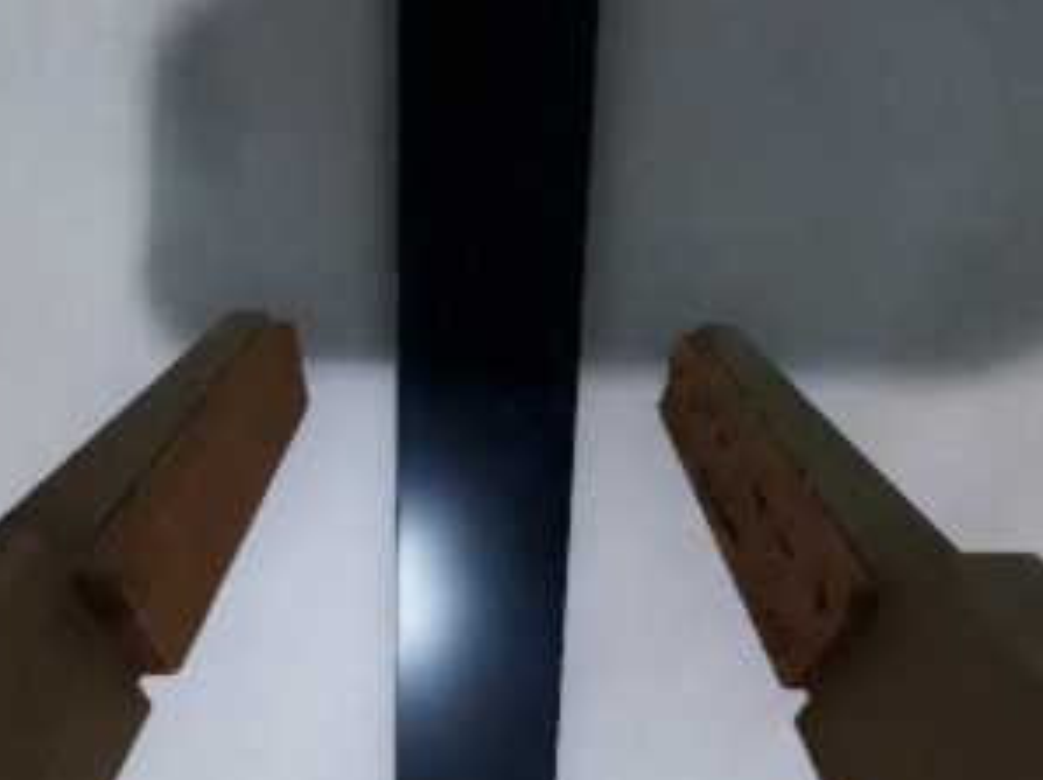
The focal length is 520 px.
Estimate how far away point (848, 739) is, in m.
0.035
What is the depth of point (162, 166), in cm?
8.3
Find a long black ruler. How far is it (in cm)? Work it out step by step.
Pixel: (502, 508)
Endpoints: (396, 383), (577, 385)
Apparent size = √((577 − 396)² + (385 − 383)²) = 181 px
Actual size ≈ 2.9 cm
Distance = focal length × actual size ÷ apparent size = 520 × 2.9 ÷ 181 = 8.3 cm
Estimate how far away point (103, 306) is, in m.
0.086
